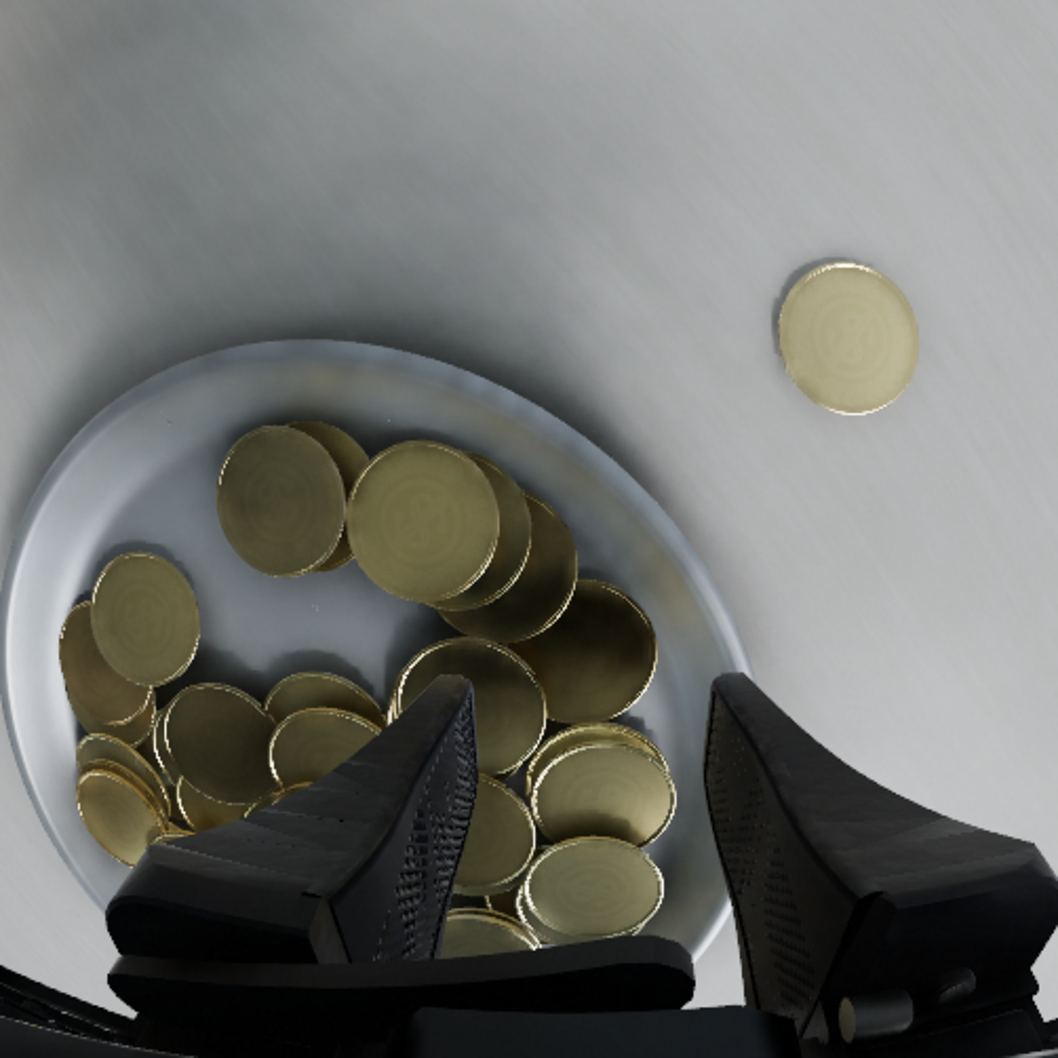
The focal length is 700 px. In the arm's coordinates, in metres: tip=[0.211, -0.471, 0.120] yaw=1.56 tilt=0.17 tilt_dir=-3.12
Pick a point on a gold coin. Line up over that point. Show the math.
Gold coin: at (148, 639)
Going straight down, the gripper lands at: (592, 661)
Error right in the picture ≈ -0.109 m
Error up in the picture ≈ 0.002 m
Picture right, in the arm's axes = (cos(yaw), sin(yaw)) = (cos(1.56), sin(1.56)) = (0.011, 1.000)
Picture up, in the arm's axes = (-sin(yaw), cos(yaw)) = (-1.000, 0.011)
Move = error right · picture right + error up · picture up = -0.109 · (0.011, 1.000) + 0.002 · (-1.000, 0.011) = (-0.003, -0.109) m
New position = tip + move = (0.211, -0.471) + (-0.003, -0.109) = (0.208, -0.580) m
Length of the move = √((-0.003)² + (-0.109)²) = 0.109 m
Already lined up (within 0.02 m)? 0.109 ≥ 0.02, so no
